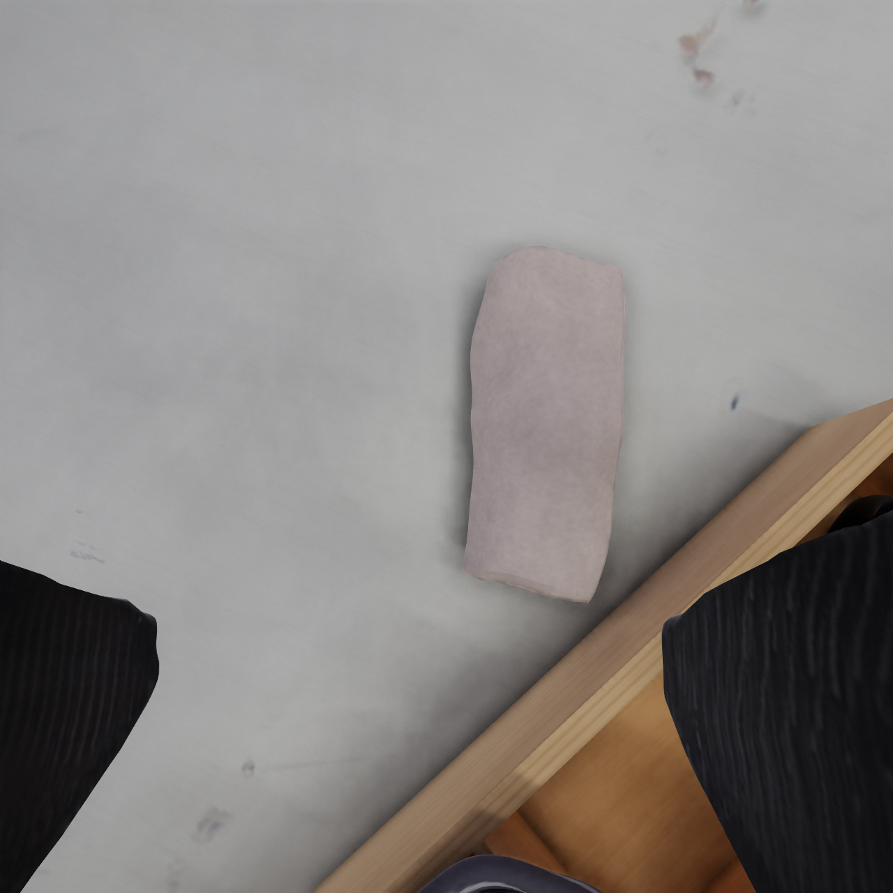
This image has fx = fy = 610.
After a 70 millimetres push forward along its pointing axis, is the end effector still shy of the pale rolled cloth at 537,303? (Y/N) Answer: Y.
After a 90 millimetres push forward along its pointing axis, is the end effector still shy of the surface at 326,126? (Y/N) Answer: Y.
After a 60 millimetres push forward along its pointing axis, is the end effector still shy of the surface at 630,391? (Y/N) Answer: Y.
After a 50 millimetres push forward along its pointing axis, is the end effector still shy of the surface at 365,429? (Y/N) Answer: Y.
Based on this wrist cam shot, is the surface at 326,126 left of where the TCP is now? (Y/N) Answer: Y.
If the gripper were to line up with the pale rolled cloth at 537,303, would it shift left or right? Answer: right
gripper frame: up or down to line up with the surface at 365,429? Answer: Down.
